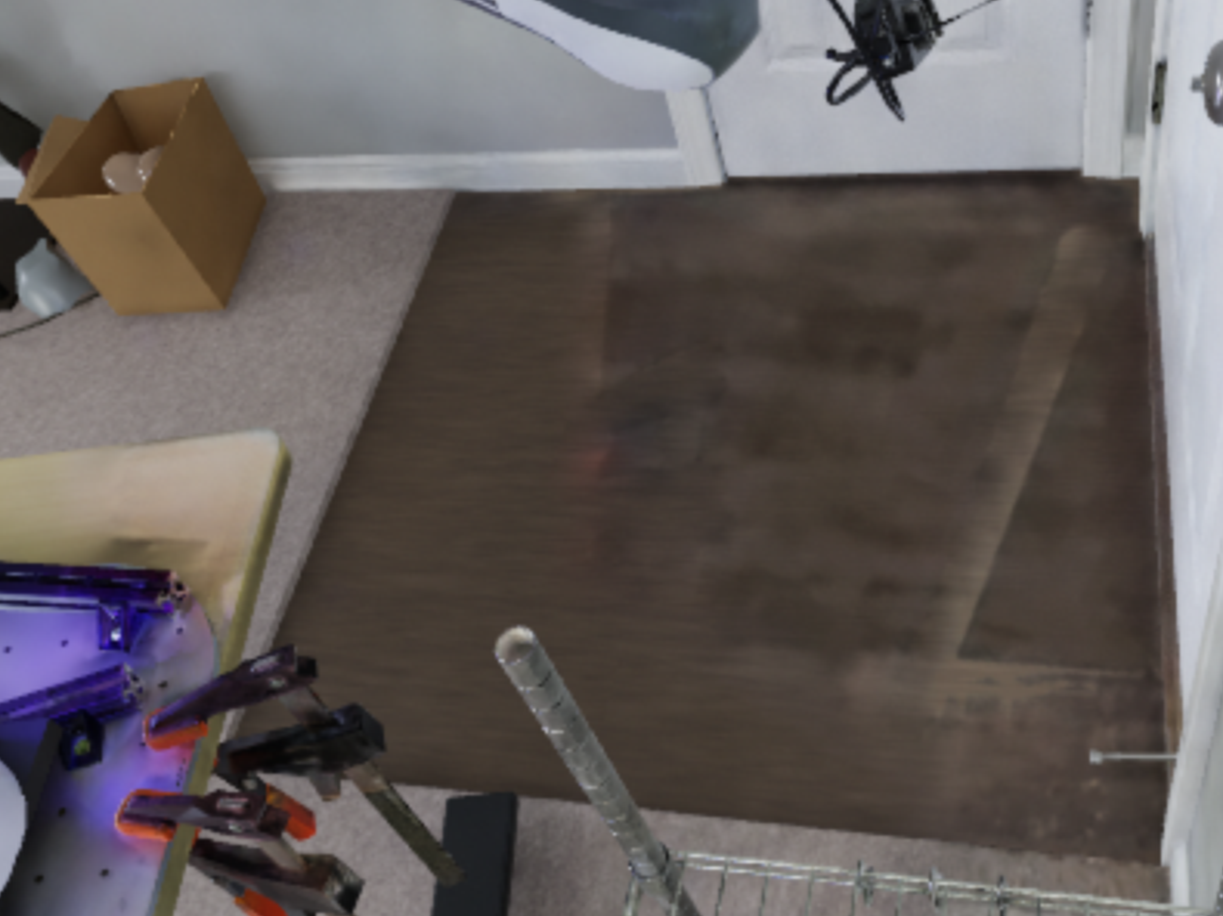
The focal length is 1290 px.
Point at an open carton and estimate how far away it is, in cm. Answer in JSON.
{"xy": [143, 227], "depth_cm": 211.3}
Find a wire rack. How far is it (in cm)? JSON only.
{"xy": [651, 874], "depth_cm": 88.2}
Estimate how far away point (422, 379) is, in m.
2.079
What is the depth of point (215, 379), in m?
2.143
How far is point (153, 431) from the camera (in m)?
2.085
